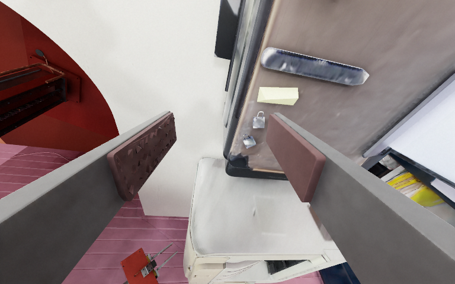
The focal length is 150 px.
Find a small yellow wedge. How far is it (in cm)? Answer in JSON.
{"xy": [280, 98], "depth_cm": 17.0}
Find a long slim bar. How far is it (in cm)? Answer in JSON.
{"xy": [293, 64], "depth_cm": 14.9}
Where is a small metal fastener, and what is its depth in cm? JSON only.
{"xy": [256, 122], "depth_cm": 19.9}
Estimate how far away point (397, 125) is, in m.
0.208
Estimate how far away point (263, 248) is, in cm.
31.0
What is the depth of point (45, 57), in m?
0.674
